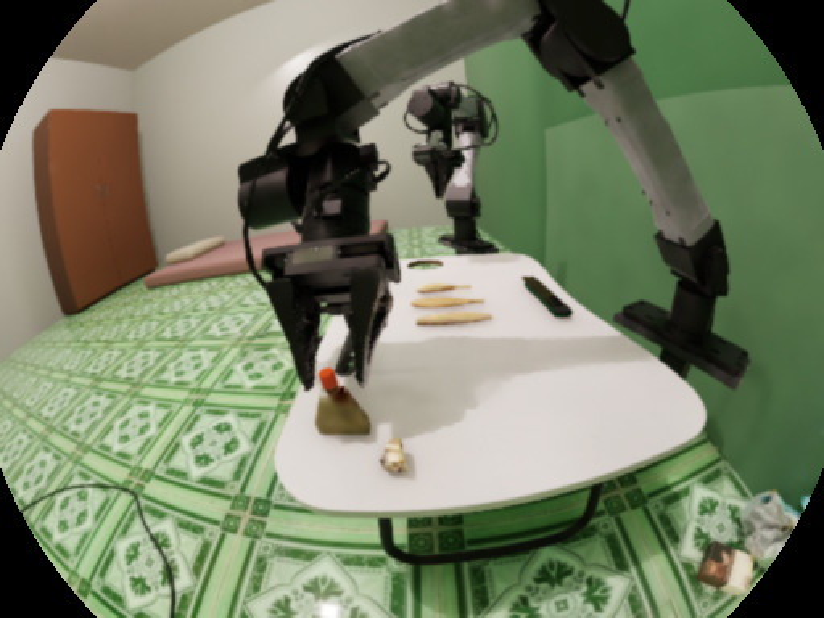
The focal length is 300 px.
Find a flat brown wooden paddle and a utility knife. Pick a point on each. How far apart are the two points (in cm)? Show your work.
Flat brown wooden paddle: pixel (444, 301), depth ~ 43.4 cm
Utility knife: pixel (536, 290), depth ~ 43.8 cm
Offset in the image plane ~ 14.4 cm
Depth offset = 43.8 - 43.4 = 0.4 cm
Total distance = sqrt(offset in the image plane**2 + depth offset**2) = sqrt(14.4**2 + 0.4**2) = 14.4 cm
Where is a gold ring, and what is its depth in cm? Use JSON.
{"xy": [396, 464], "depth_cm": 17.9}
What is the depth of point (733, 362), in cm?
20.5
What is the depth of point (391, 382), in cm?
28.4
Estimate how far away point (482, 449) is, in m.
0.200
